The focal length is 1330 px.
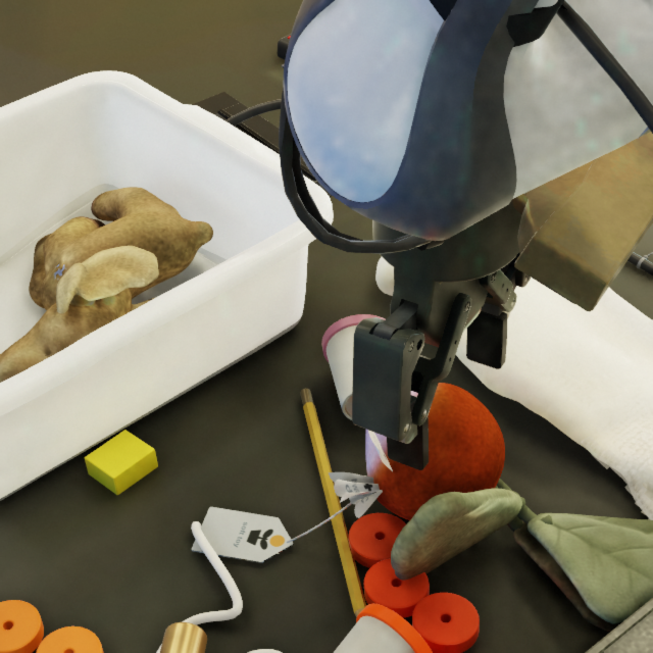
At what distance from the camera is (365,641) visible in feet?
2.139

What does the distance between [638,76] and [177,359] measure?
0.436 meters

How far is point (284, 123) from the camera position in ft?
1.717

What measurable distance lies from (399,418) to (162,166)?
0.404 meters

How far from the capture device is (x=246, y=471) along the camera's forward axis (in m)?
0.805

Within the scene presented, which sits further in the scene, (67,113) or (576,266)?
(67,113)

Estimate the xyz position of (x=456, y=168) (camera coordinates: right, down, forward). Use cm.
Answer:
(4.1, -5.0, 42.2)

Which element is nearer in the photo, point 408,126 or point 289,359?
point 408,126

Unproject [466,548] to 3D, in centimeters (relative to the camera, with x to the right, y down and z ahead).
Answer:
(7.7, 12.2, 73.0)

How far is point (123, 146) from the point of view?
1.002 meters

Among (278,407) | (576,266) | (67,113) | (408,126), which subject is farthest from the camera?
(67,113)

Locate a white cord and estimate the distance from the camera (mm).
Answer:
(235, 595), 718 mm

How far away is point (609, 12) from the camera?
0.440 meters

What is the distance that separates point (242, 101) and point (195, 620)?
0.558 metres

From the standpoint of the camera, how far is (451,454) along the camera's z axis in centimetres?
71.8

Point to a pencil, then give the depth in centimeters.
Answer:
(329, 491), 77.9 centimeters

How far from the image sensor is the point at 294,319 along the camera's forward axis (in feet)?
2.927

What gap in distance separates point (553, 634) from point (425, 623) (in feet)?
0.223

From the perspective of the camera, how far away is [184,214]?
38.34 inches
